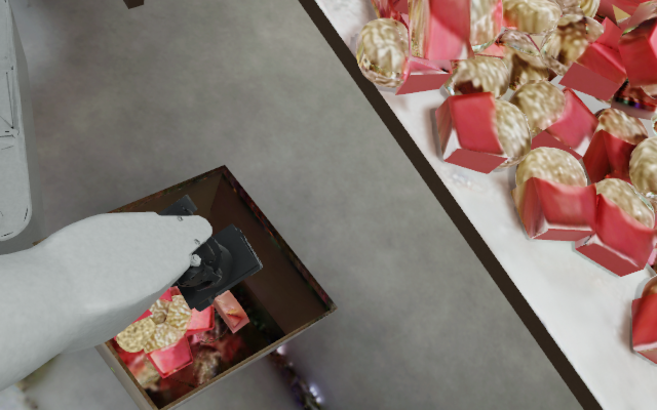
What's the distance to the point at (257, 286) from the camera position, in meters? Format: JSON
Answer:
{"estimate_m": 1.077}
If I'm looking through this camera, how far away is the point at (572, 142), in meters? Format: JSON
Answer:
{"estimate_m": 0.571}
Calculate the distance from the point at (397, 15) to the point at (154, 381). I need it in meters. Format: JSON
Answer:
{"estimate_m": 0.763}
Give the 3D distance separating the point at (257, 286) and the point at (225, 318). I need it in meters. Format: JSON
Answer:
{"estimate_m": 0.085}
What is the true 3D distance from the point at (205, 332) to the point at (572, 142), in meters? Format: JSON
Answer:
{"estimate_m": 0.732}
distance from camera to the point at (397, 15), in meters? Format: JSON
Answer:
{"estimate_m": 0.566}
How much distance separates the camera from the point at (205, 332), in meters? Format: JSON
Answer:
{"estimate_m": 1.047}
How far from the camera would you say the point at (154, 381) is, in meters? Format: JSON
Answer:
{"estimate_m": 1.004}
